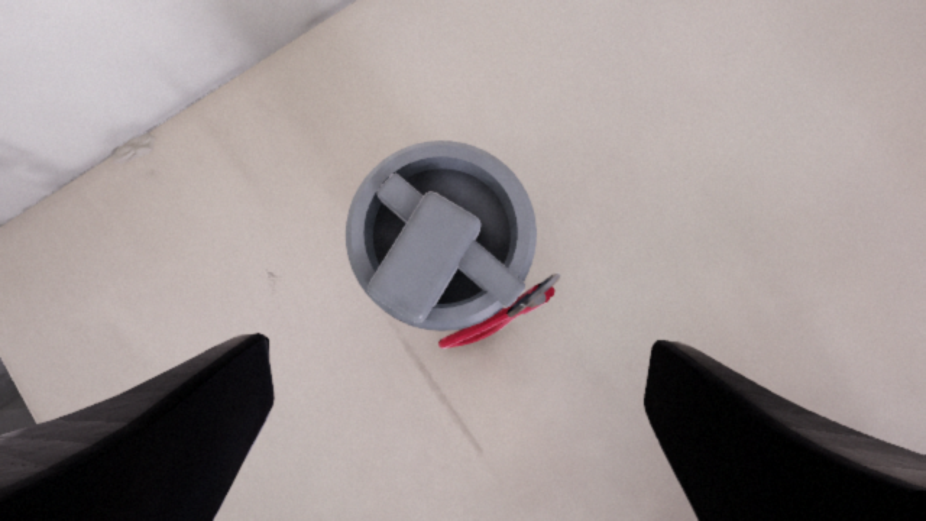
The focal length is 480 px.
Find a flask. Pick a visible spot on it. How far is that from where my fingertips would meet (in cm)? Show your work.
Where the fingertips would meet: at (467, 377), depth ~ 12.2 cm
Flask: at (475, 252), depth ~ 18.8 cm
Ahead = object depth - fingertip depth = 18.8 - 12.2 = 6.6 cm
Right of the fingertips ~ 0.4 cm
Down from the fingertips ~ -3.3 cm
Distance = sqrt(ahead**2 + right**2 + down**2) = sqrt(6.6**2 + 0.4**2 + (-3.3)**2) = 7.4 cm
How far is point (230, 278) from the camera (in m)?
0.331
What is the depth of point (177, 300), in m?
0.329
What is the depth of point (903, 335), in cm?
32.6
